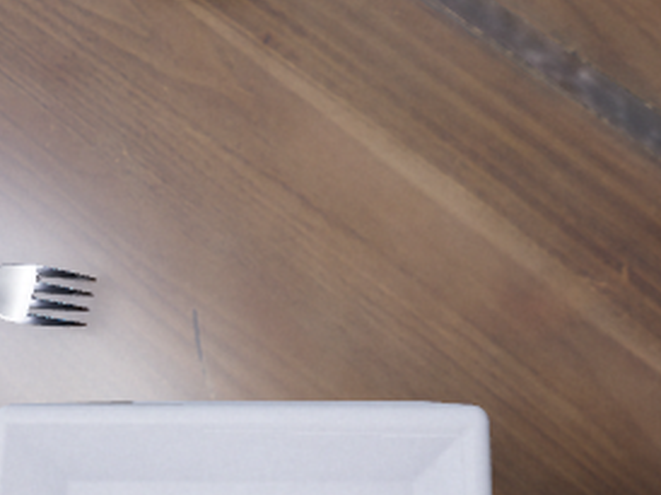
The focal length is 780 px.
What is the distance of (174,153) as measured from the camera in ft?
1.14

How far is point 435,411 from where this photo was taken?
0.278 ft

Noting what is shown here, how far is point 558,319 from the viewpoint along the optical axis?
0.34 metres

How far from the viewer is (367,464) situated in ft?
0.28

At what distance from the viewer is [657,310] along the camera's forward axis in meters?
0.34

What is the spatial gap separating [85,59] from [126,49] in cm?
1.9

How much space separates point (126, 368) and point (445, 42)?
20.3 cm

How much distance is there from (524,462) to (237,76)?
209 mm

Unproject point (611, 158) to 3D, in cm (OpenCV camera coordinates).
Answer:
(12.6, -4.0, 34.9)

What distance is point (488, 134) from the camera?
1.150ft

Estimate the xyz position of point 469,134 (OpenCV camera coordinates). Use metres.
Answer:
(0.063, -0.051, 0.351)

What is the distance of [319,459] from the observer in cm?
8.5

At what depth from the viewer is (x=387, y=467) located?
0.09 meters

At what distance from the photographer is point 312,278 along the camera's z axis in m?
0.34

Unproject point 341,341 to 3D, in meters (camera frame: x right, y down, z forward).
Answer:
(0.005, 0.039, 0.333)
